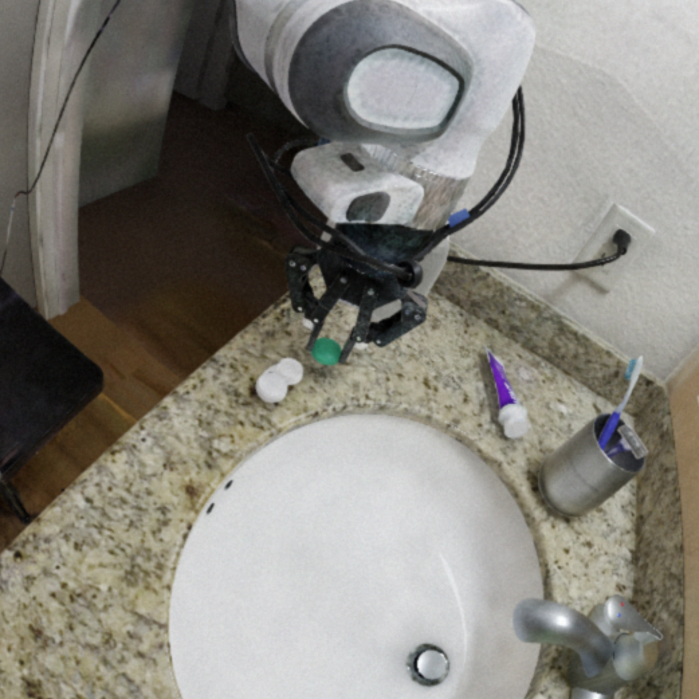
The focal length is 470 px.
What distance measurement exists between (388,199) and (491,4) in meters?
0.144

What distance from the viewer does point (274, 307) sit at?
56.6 cm

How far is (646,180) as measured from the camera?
19.51 inches

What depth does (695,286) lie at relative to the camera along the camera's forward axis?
20.98 inches

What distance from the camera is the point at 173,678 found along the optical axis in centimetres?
27.0

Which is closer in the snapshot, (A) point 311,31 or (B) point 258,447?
(A) point 311,31

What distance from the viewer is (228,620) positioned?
0.409 metres

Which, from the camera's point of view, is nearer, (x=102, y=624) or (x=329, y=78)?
(x=329, y=78)

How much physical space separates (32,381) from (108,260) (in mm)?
1427

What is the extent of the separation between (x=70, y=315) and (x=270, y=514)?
1383mm

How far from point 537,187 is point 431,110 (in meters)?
0.398

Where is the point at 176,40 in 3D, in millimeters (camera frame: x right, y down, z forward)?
(-812, -1339, 1699)

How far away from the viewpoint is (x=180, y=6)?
1561 millimetres

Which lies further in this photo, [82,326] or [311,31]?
[82,326]

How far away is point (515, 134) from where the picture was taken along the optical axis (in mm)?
348

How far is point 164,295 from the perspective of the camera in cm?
172.7

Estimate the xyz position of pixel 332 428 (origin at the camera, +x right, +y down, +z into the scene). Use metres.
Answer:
(-0.020, 0.089, 0.529)
